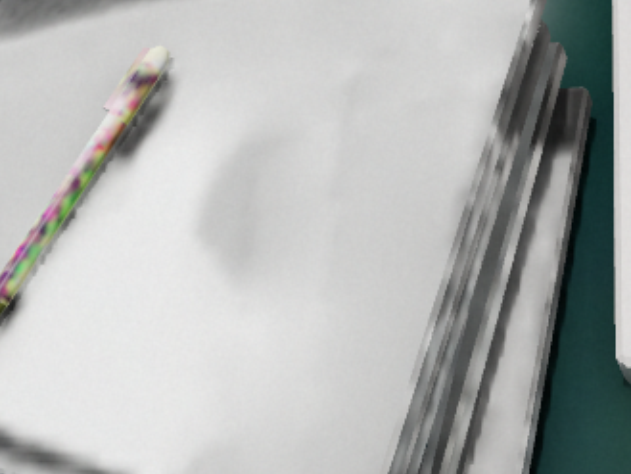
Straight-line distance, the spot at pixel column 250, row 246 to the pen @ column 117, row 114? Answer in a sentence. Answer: That's roughly 6.3cm.
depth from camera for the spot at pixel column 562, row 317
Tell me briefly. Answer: About 23.7cm from the camera.
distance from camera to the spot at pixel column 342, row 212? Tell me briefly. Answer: About 20.7cm from the camera.
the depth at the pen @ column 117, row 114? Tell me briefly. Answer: 24.9cm or so.
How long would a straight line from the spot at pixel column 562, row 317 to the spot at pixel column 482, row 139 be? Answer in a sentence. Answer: It comes to 6.1cm.
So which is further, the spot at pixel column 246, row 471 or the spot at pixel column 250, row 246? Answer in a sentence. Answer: The spot at pixel column 250, row 246 is the farther one.
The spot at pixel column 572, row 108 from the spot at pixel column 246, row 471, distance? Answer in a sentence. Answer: I get 13.2cm.
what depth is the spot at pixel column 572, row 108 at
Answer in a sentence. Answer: It's roughly 25.0cm from the lens.
